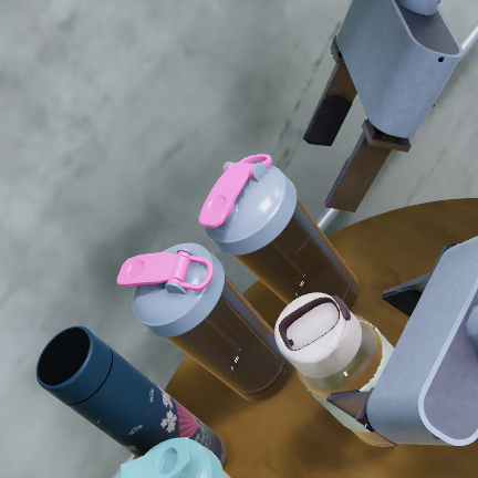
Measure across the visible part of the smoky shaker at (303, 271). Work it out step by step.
Physical size ≈ 7.4 cm
Endpoints: (277, 295), (332, 245)
Size in the image = √((332 − 277)² + (295 − 245)²) = 74 px
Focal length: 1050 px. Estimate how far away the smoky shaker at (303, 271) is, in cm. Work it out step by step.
Depth = focal length × physical size ÷ size in the image = 1050 × 7.4 ÷ 74 = 105.0 cm
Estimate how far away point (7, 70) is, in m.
1.198
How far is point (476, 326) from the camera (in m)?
0.661
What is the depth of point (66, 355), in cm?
92.7
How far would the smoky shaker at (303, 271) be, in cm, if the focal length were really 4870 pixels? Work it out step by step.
Depth = focal length × physical size ÷ size in the image = 4870 × 7.4 ÷ 74 = 487.0 cm
